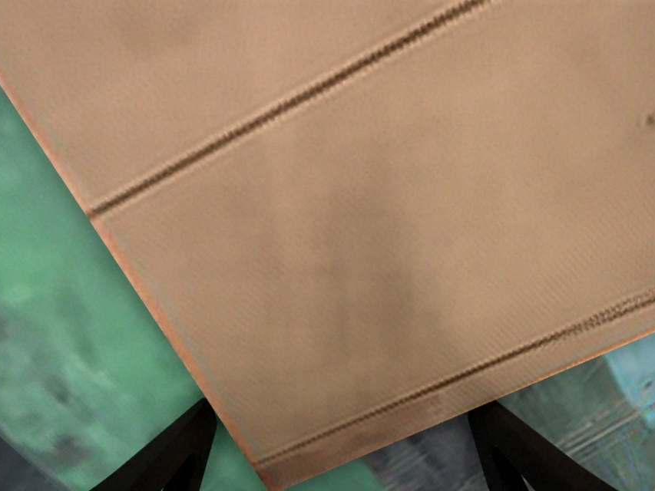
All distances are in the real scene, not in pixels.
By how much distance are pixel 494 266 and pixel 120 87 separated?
0.348 feet

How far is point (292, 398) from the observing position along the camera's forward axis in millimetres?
84

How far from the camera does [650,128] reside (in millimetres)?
67

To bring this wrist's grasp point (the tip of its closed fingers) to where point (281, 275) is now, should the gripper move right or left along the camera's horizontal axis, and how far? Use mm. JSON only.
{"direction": "left", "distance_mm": 18}

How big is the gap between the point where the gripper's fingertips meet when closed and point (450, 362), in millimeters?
41

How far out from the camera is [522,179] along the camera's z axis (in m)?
0.071

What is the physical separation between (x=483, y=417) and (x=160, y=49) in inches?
5.33

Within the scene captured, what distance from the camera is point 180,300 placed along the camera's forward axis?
80mm

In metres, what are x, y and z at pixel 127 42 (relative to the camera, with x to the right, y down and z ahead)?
(-0.047, -0.048, 0.068)

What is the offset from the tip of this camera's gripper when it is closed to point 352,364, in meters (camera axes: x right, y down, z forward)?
(0.002, -0.021, -0.015)

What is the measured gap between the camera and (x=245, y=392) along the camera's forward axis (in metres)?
0.084

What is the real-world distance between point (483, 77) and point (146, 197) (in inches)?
3.56

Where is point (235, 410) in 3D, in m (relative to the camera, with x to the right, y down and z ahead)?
(-0.028, 0.050, 0.086)

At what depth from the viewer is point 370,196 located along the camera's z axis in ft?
0.239

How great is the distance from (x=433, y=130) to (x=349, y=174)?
24 millimetres

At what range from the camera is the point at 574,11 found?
6.3 cm

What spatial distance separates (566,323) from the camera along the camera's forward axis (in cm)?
7.7

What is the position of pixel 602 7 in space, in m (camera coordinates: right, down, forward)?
(0.065, -0.056, 0.063)

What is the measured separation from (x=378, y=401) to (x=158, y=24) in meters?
0.115

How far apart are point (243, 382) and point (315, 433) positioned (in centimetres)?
2.8

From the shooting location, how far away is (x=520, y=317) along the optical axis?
0.078 meters
